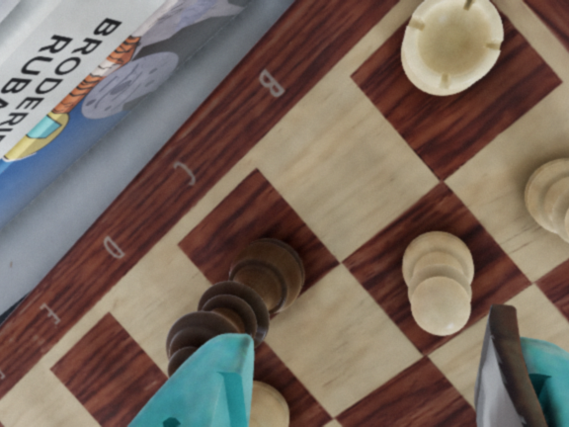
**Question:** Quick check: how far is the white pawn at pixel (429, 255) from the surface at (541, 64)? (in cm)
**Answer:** Roughly 4.5 centimeters in a straight line.

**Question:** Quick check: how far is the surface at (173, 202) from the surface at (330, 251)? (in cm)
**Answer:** Roughly 4.2 centimeters in a straight line.

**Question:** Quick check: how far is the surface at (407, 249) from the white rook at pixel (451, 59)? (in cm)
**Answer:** Roughly 5.1 centimeters in a straight line.

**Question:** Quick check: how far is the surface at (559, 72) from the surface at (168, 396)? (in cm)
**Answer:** Roughly 9.6 centimeters in a straight line.

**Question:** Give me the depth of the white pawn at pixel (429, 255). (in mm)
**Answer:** 109 millimeters or so.

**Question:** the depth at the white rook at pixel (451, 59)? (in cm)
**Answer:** The white rook at pixel (451, 59) sits about 7.7 centimeters away.

